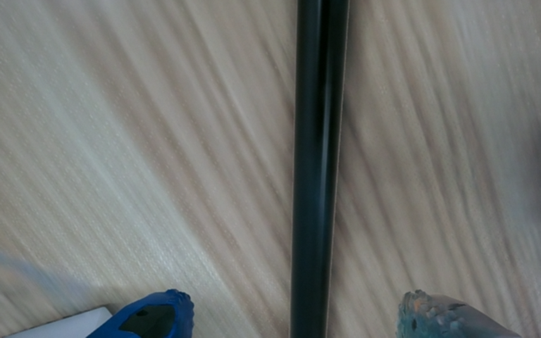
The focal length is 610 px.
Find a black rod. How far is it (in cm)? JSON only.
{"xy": [315, 122], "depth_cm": 14.1}
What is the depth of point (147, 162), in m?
0.161
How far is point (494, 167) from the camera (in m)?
0.160
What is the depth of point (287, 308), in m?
0.187
